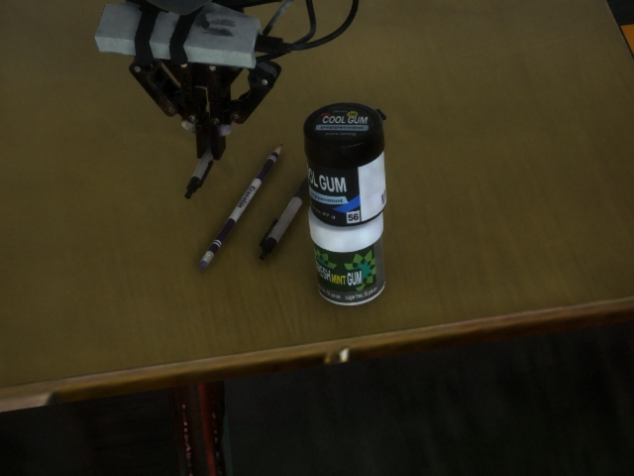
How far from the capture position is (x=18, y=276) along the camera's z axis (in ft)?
7.004

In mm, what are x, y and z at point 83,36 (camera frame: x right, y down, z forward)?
(-227, -196, 2441)

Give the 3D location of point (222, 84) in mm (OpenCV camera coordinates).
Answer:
(-81, -130, 2133)

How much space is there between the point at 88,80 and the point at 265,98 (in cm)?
17.6

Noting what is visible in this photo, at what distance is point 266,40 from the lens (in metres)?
2.007

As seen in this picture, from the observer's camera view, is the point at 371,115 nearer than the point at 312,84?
Yes

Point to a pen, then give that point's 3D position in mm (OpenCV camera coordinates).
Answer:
(204,163), at (-97, -65, 2168)

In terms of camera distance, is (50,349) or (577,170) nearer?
(50,349)

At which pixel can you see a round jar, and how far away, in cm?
(344,276), 204.8 cm

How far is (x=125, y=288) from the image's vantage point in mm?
2111

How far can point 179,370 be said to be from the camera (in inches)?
79.95

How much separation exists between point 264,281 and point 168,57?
0.213 metres

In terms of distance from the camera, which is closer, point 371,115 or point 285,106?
point 371,115

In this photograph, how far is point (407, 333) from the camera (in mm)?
2041

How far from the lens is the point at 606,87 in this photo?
7.556 ft

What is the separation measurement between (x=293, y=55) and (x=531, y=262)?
1.316 feet

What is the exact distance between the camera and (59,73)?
238.9 centimetres

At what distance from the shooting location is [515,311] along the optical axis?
6.718 ft

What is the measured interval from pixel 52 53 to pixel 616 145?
0.565 metres
